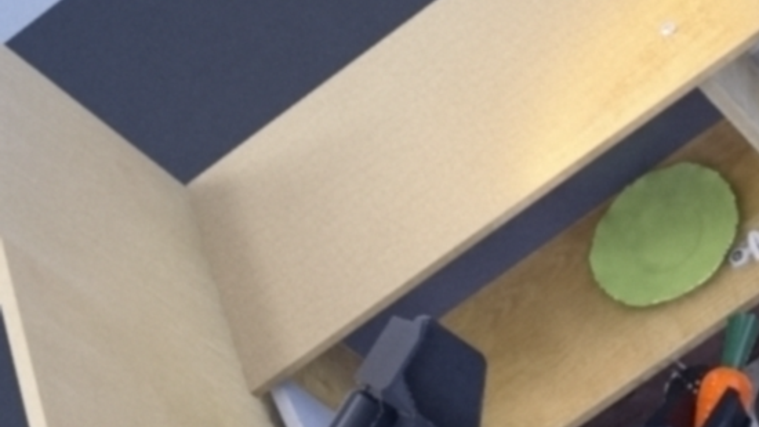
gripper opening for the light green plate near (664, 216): 0.3 ft
